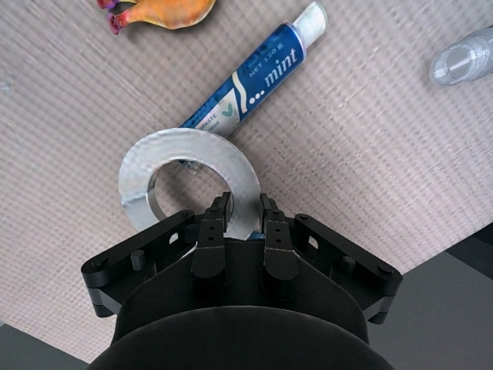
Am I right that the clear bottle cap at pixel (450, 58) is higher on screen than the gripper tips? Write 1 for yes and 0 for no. 1
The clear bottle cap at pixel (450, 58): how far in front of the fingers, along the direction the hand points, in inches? approximately 1.3 in
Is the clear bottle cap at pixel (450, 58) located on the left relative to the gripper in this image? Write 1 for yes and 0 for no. 0
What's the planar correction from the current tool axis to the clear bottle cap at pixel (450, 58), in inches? right: 7.2 in, then up: 5.0 in
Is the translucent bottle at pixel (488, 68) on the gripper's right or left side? right
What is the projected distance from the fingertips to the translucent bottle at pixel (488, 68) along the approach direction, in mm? approximately 20 mm
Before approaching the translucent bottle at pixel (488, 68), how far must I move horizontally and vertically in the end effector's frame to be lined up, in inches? right: 8.1 in, then up: 4.6 in
